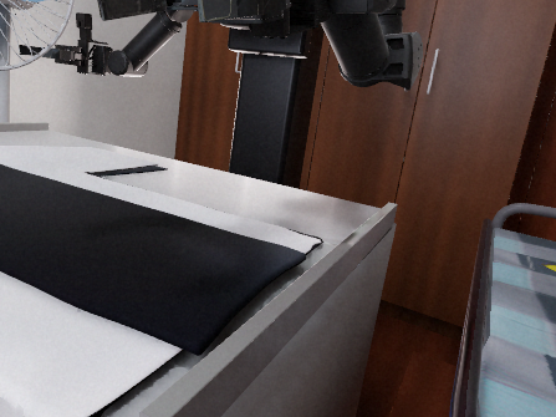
Between pixel <342, 121> and pixel <185, 136>, the one that lies farther from the camera is pixel <185, 136>.
A string stretched from pixel <525, 310> to pixel <185, 136> would measure 73.6 in.
Pixel <263, 398> appears at a camera distance of 12.4 in.
Pixel <337, 201> and pixel <366, 243> sit about 8.4 in from each other.
The camera is separated from pixel <525, 310> by 25.9 in.
A string stretched from pixel <342, 121> to pixel <263, 398> would measure 65.5 in.
